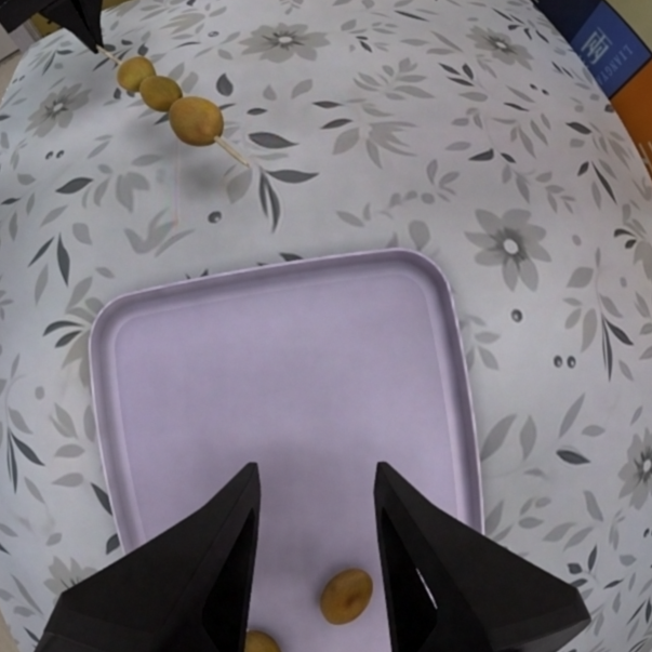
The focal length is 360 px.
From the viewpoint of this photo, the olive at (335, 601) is 152 mm away.
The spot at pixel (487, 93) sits 253 mm from the camera.
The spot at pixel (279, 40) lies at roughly 253 mm from the camera.
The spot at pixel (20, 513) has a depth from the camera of 171 mm.
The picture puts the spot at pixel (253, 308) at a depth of 203 mm.
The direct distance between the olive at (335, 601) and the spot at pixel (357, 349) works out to 142 mm.
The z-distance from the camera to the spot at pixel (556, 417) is 204 mm.
